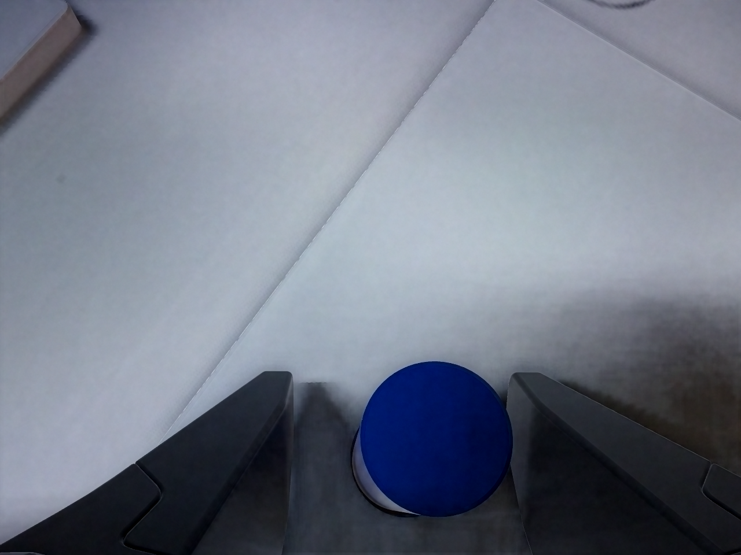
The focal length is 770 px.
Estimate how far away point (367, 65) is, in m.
0.149
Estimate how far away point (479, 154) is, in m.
0.130
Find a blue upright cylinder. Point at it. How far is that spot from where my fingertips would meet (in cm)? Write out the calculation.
Where the fingertips would meet: at (400, 407), depth: about 10.9 cm
Blue upright cylinder: at (432, 426), depth: about 8.1 cm
Forward = object depth - fingertip depth = 8.1 - 10.9 = -2.8 cm
Right of the fingertips: about 0.2 cm
Down from the fingertips: about -0.3 cm
Total distance = sqrt(forward^2 + right^2 + down^2) = sqrt((-2.8)^2 + 0.2^2 + (-0.3)^2) = 2.8 cm
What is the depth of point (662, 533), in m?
0.066
